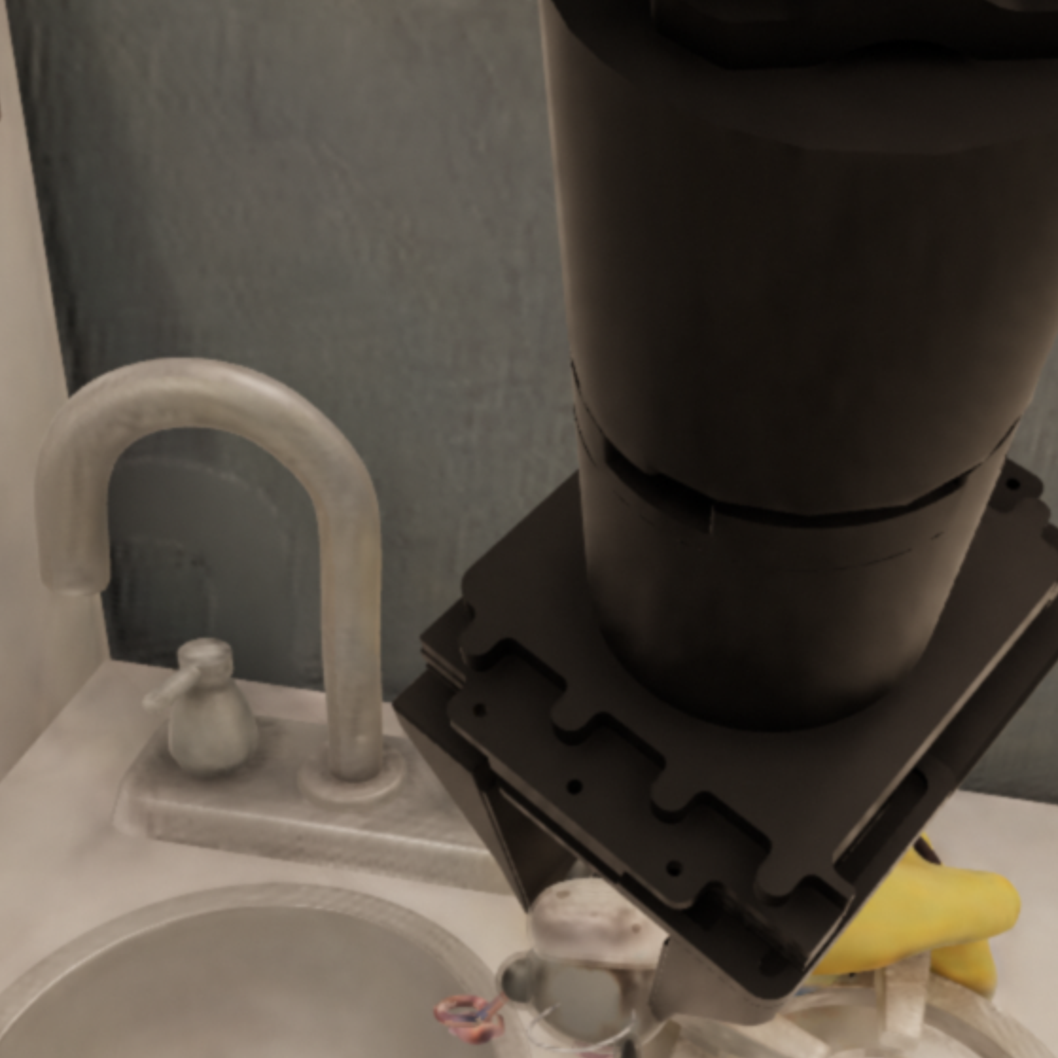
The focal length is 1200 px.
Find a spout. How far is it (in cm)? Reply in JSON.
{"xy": [123, 390], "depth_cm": 32.5}
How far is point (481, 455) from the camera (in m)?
0.423
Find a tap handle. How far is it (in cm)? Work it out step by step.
Position in the image: (207, 689)
Endpoints: (177, 650), (219, 775)
Size in pixels = sqrt((219 - 177)^2 + (775 - 650)^2) = 132 px
Physical size: about 4.6 cm
Depth = focal length * physical size / size in pixels = 1200 * 4.6 / 132 = 41.8 cm
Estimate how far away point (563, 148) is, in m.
0.111
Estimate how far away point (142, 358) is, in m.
0.414
